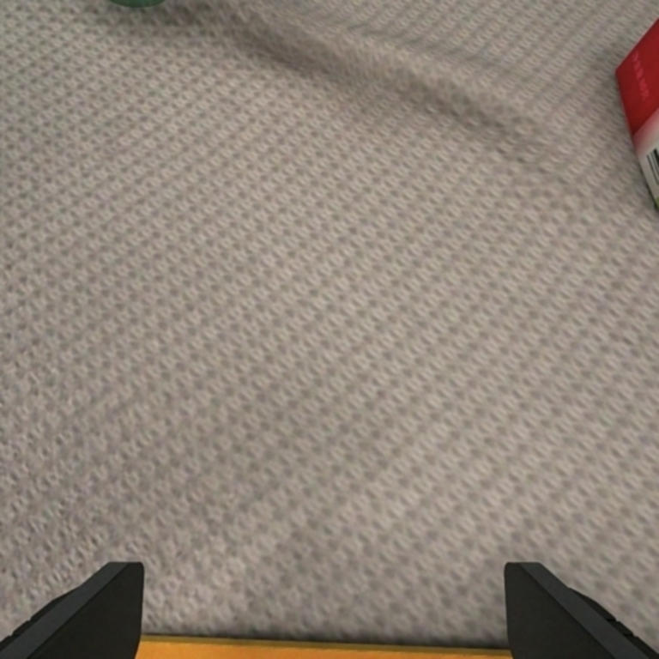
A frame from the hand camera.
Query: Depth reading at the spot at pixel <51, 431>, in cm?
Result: 16.9 cm
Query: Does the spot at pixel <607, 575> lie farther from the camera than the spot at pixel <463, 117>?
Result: no
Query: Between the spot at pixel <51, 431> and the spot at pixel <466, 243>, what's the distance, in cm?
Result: 21.9 cm
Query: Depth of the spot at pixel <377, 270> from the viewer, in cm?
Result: 18.6 cm
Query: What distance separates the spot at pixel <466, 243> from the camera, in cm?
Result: 18.9 cm
